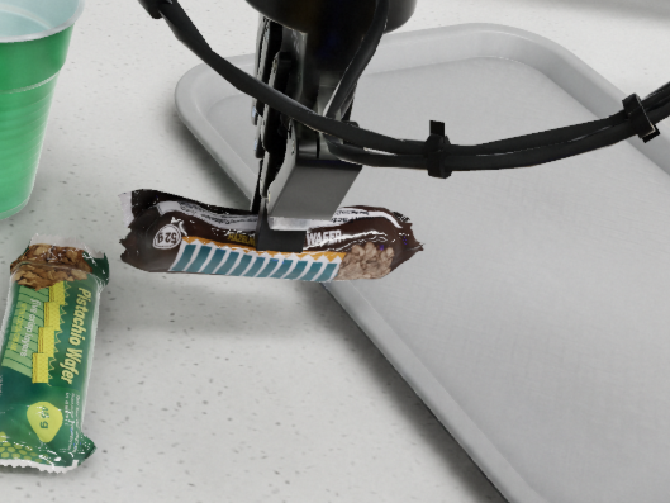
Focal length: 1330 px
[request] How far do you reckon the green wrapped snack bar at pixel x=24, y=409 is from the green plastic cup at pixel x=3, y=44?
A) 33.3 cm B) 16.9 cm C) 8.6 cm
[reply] B
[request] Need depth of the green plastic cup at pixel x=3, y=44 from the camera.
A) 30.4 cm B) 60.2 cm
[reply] B
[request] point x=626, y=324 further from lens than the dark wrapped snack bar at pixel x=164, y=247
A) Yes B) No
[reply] A
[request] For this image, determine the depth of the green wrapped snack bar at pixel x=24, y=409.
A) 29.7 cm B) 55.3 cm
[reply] B
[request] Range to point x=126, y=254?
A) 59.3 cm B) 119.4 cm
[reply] A
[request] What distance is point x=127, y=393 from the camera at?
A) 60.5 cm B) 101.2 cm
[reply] A
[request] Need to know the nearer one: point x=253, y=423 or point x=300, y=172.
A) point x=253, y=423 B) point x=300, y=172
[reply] B
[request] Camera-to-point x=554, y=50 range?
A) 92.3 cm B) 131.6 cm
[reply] A
